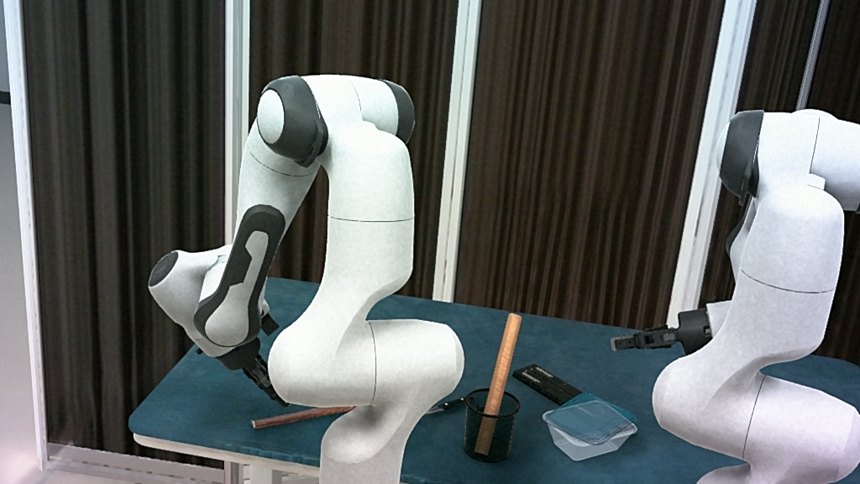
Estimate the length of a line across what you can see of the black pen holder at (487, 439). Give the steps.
Actual span ≈ 8.4 cm
Edge pixels: (466, 424), (514, 426)
Apparent span = sqrt((514 - 466)^2 + (426 - 424)^2) = 48 px
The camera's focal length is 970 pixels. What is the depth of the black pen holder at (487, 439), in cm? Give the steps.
Depth = focal length * actual span / apparent span = 970 * 8.4 / 48 = 169.8 cm
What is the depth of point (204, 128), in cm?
227.6
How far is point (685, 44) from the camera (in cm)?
229.4
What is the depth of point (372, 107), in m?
1.26
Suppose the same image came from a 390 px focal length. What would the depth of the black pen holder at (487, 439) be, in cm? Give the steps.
Depth = focal length * actual span / apparent span = 390 * 8.4 / 48 = 68.2 cm
